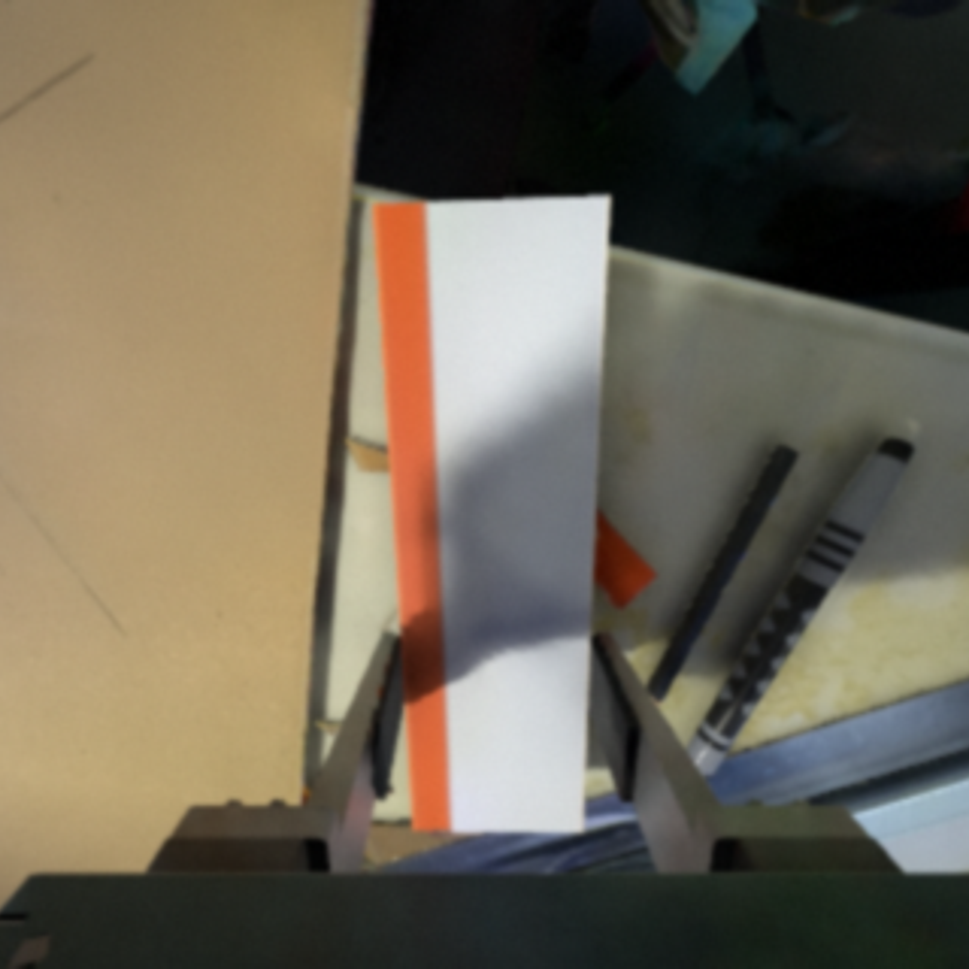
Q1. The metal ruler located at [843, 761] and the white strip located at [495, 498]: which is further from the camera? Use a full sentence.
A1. Out of the metal ruler located at [843, 761] and the white strip located at [495, 498], the one further from the camera is the metal ruler.

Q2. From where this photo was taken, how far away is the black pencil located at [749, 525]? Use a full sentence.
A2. The black pencil located at [749, 525] sits 15.9 centimetres from the camera.

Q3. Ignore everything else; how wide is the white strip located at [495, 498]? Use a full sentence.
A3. In reality, the white strip located at [495, 498] is 5.8 centimetres wide.

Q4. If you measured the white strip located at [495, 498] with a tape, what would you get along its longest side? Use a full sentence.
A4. The overall length of the white strip located at [495, 498] works out to 19.4 centimetres.

